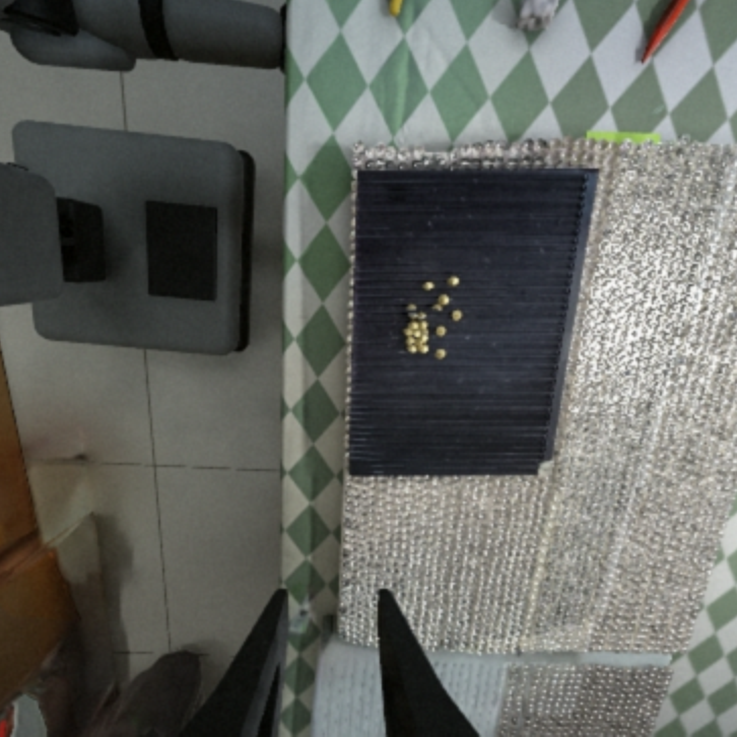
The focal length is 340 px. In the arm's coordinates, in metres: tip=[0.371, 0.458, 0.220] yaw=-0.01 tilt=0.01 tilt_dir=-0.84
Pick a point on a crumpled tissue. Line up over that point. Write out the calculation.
Crumpled tissue: pixel (547, 1)
Spot straight below the gripper: (335, 393)
Gap right in the image ≈ 0.118 m
Gap up in the image ≈ 0.237 m
Image right, in the arm's axes = (cos(yaw), sin(yaw)) = (cos(-0.01), sin(-0.01)) = (1.000, -0.010)
Image up, in the arm's axes = (-sin(yaw), cos(yaw)) = (0.010, 1.000)
Move = gap right × image right + gap up × image up = 0.118 × (1.000, -0.010) + 0.237 × (0.010, 1.000) = (0.120, 0.236) m
Goal = tip + move = (0.371, 0.458) + (0.120, 0.236) = (0.491, 0.694) m
Length of the move = √(0.120² + 0.236²) = 0.265 m
Lined up to begin with (within 0.02 m)? 0.265 ≥ 0.02, so no
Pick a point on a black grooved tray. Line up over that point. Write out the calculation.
Black grooved tray: pixel (459, 222)
Spot straight below the gripper: (335, 393)
Gap right in the image ≈ 0.075 m
Gap up in the image ≈ 0.120 m
Image right, in the arm's axes = (cos(yaw), sin(yaw)) = (cos(-0.01), sin(-0.01)) = (1.000, -0.010)
Image up, in the arm's axes = (-sin(yaw), cos(yaw)) = (0.010, 1.000)
Move = gap right × image right + gap up × image up = 0.075 × (1.000, -0.010) + 0.120 × (0.010, 1.000) = (0.076, 0.119) m
Goal = tip + move = (0.371, 0.458) + (0.076, 0.119) = (0.447, 0.577) m
Length of the move = √(0.076² + 0.119²) = 0.141 m
Lined up to begin with (within 0.02 m)? 0.141 ≥ 0.02, so no
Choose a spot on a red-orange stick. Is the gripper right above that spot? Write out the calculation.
Red-orange stick: pixel (662, 27)
Spot straight below the gripper: (335, 393)
Gap right in the image ≈ 0.191 m
Gap up in the image ≈ 0.229 m
Image right, in the arm's axes = (cos(yaw), sin(yaw)) = (cos(-0.01), sin(-0.01)) = (1.000, -0.010)
Image up, in the arm's axes = (-sin(yaw), cos(yaw)) = (0.010, 1.000)
Move = gap right × image right + gap up × image up = 0.191 × (1.000, -0.010) + 0.229 × (0.010, 1.000) = (0.193, 0.227) m
Goal = tip + move = (0.371, 0.458) + (0.193, 0.227) = (0.564, 0.685) m
Length of the move = √(0.193² + 0.227²) = 0.298 m
Lined up (within 0.02 m)? 0.298 ≥ 0.02, so no
